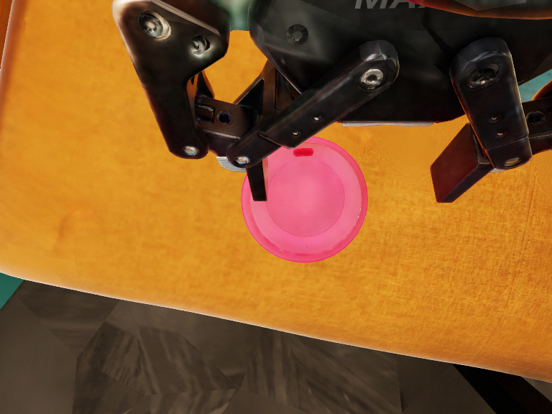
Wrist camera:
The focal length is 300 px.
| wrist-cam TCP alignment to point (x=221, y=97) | Left: 113 millimeters / up: 210 millimeters. |
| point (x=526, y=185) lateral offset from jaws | Right: 270 millimeters. |
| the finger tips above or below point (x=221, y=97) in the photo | Below. |
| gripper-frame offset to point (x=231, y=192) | Left: 102 millimeters / up: 100 millimeters / forward: 196 millimeters. |
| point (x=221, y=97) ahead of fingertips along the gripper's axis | 144 millimeters. |
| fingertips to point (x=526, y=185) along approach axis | 190 millimeters. |
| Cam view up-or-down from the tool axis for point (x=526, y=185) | Up. |
